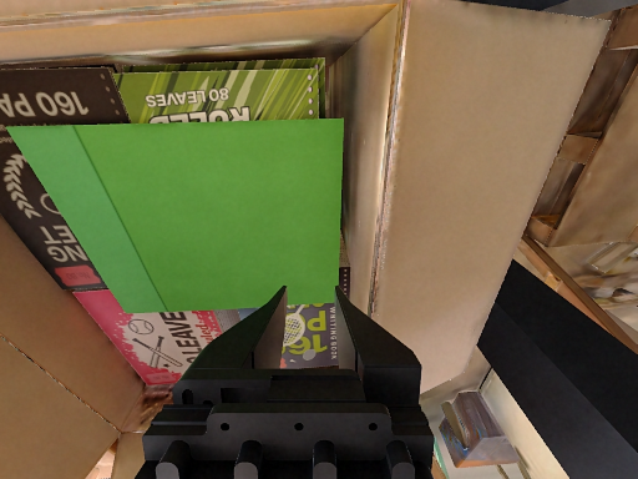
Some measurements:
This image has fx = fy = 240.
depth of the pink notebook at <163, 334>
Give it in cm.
31.5 centimetres
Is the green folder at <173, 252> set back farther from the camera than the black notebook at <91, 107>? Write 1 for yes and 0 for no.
1
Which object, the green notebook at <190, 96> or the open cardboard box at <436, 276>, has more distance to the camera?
the open cardboard box
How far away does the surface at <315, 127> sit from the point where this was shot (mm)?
192 millimetres
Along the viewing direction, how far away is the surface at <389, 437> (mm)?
65 millimetres
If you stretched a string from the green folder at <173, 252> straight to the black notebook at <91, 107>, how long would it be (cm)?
13.2 centimetres
